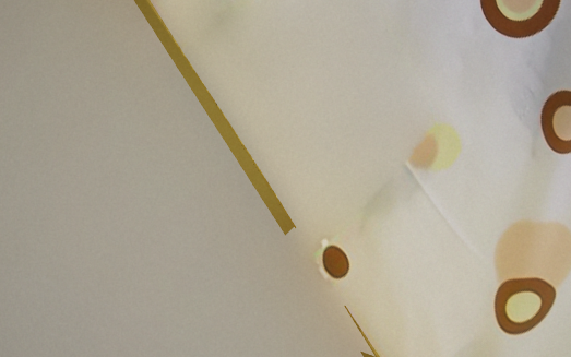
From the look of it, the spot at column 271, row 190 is 6ft from the camera.
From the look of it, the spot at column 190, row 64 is 7ft from the camera.
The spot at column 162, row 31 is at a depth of 7ft.
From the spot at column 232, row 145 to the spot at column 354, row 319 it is 1ft.
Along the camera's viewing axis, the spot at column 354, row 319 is 6ft out.
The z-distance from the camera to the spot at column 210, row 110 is 7ft.
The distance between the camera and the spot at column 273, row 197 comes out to 6ft.
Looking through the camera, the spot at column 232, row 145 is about 7ft away.
